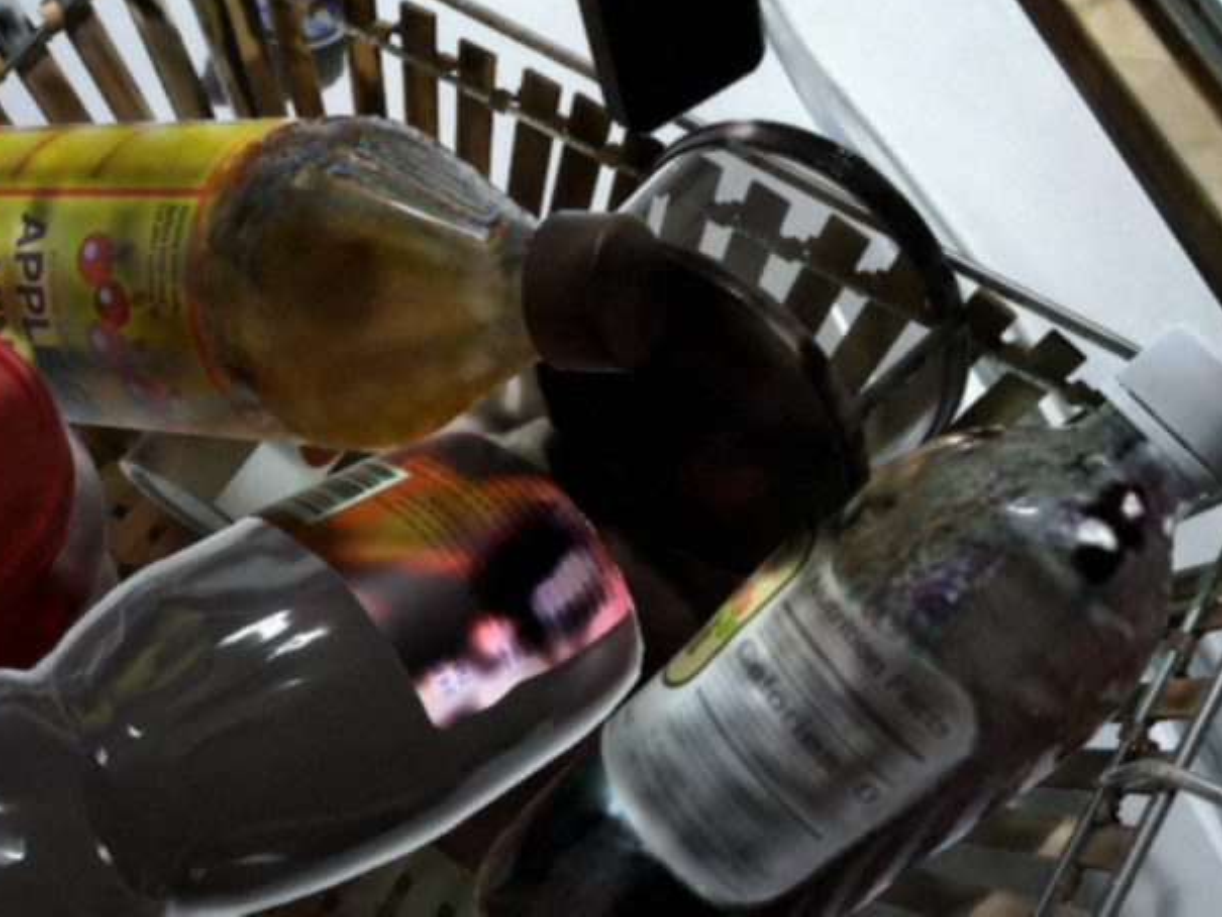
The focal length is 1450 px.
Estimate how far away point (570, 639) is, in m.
0.307
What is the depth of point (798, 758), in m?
0.273
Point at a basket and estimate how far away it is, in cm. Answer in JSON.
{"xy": [1071, 841], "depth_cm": 27.3}
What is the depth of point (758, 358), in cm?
28.6
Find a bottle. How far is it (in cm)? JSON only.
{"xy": [889, 689], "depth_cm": 26.7}
